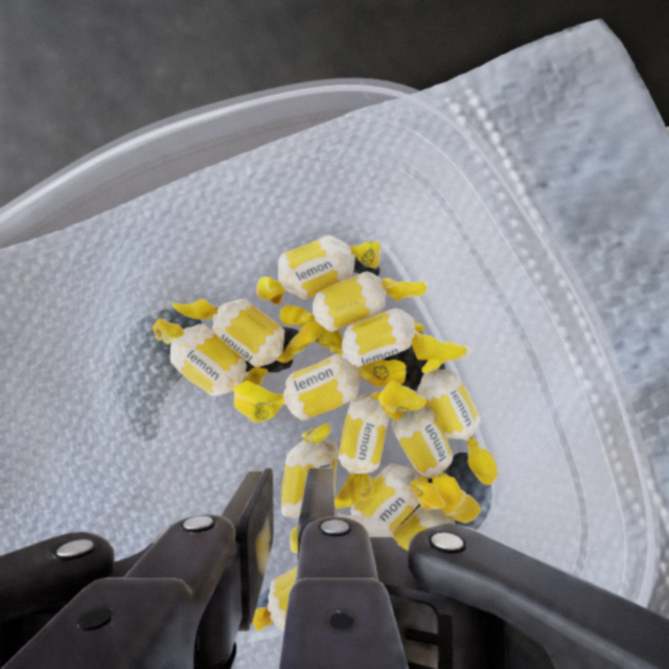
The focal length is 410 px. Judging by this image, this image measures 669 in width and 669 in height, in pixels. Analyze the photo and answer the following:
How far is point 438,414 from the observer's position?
139 mm

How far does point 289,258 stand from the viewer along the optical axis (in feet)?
0.46

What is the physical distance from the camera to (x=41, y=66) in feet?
0.54

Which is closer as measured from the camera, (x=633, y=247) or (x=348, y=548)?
(x=348, y=548)

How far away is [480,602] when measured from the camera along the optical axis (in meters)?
0.06

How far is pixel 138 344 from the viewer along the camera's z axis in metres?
0.15

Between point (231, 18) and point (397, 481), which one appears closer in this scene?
point (397, 481)

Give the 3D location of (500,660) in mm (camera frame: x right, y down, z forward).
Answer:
(26, 52, 64)

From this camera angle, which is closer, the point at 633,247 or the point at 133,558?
the point at 133,558

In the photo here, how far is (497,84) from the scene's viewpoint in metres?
0.15

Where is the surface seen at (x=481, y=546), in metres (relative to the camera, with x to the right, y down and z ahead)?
(0.023, 0.033, 0.063)

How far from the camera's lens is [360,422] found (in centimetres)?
13.8

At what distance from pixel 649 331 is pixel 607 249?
0.03 m

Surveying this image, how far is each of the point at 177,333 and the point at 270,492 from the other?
0.201 feet

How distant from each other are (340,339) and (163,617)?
10.5 centimetres

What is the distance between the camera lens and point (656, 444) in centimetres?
15.2

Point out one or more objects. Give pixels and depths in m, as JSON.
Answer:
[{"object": "sweet", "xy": [373, 331], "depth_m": 0.136}]

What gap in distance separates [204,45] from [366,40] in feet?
0.22
